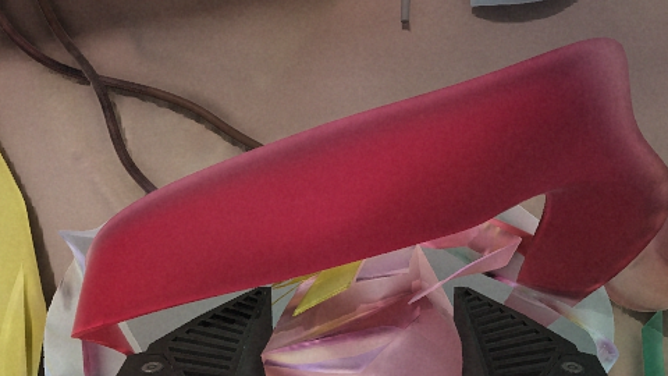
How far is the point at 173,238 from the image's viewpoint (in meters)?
0.17

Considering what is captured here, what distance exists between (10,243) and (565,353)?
0.936 ft

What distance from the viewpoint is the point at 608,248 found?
245mm

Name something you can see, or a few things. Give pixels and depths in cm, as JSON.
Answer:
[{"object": "dark brown cable", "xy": [132, 173], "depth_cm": 36.5}, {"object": "green strip", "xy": [651, 371], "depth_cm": 38.5}]

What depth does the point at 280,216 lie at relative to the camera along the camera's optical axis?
0.17 metres

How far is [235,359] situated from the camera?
163 millimetres

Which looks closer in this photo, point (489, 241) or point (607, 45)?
point (607, 45)

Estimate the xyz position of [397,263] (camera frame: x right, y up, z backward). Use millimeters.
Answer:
(19, -23, -198)

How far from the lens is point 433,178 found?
0.18 metres

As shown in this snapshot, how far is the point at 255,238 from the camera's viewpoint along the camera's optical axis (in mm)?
172

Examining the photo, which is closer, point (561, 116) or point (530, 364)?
point (530, 364)

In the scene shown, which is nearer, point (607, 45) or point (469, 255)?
point (607, 45)

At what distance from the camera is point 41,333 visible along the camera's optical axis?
1.047ft

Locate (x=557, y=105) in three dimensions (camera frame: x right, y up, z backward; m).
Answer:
(0.068, 0.025, -0.196)

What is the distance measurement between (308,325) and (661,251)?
0.23 m

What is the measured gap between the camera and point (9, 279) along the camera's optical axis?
1.098 feet

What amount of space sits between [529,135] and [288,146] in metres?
0.07

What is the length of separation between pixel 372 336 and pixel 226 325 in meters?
0.04
